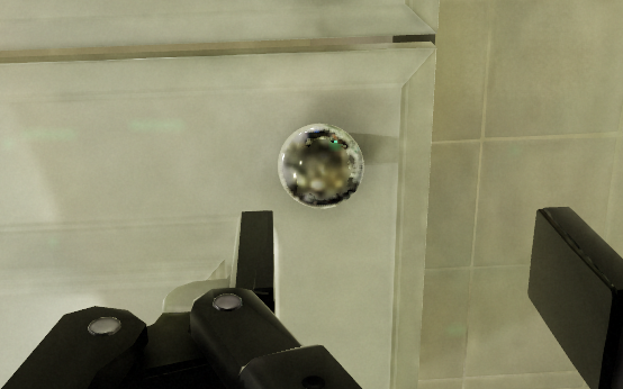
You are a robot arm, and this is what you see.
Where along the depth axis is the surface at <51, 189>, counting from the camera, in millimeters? 287 mm
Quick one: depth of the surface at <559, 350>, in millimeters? 711 mm
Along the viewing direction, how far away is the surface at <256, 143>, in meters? 0.290 m
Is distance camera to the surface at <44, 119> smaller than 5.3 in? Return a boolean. false
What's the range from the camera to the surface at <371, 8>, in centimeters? 27.8 cm
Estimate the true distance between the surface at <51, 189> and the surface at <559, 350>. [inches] 21.4 in
